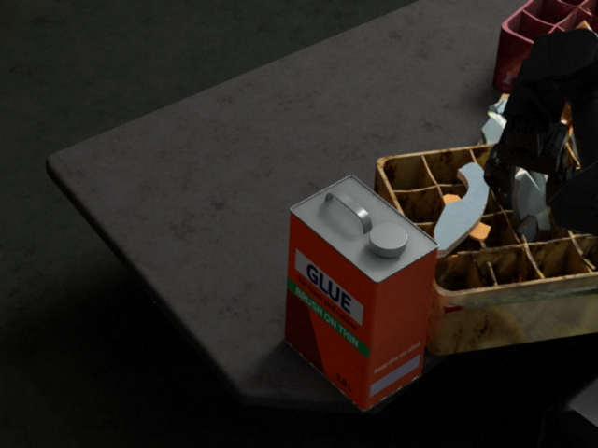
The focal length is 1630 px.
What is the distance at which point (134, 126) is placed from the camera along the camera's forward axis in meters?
2.593

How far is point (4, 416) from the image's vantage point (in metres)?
2.602

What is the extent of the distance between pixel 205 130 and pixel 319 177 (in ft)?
0.687

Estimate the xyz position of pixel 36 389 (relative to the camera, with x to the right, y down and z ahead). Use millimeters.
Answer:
(-426, 269, 2646)

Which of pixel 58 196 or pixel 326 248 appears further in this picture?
pixel 58 196

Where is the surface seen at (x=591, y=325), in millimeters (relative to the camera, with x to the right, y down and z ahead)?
(412, 143, 2290)

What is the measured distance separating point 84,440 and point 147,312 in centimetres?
29.2

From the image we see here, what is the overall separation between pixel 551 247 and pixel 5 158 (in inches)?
47.35

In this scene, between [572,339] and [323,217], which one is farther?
[572,339]

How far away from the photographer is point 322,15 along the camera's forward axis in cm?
341.5

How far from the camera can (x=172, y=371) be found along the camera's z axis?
2686 mm

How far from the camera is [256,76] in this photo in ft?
8.851

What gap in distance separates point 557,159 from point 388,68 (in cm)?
71.7

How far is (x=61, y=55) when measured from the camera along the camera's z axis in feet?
10.773

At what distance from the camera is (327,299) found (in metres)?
2.124

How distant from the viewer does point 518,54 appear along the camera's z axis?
103.15 inches
